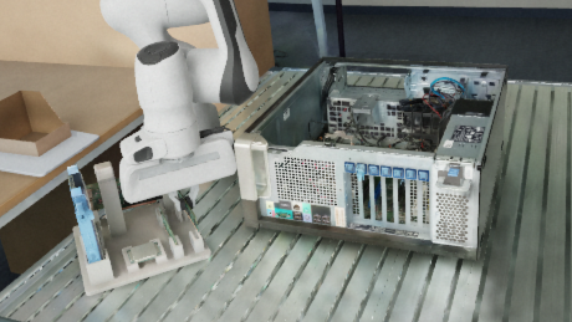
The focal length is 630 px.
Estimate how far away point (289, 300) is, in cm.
96.4
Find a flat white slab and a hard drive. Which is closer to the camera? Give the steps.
Flat white slab: at (46, 163), depth ≈ 162.5 cm
Hard drive: at (83, 202), depth ≈ 97.8 cm
Comparison: 97.8 < 162.5
Answer: hard drive
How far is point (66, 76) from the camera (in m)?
2.300
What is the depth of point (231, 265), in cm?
107.6
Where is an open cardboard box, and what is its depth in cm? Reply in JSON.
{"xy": [19, 113], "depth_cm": 177.1}
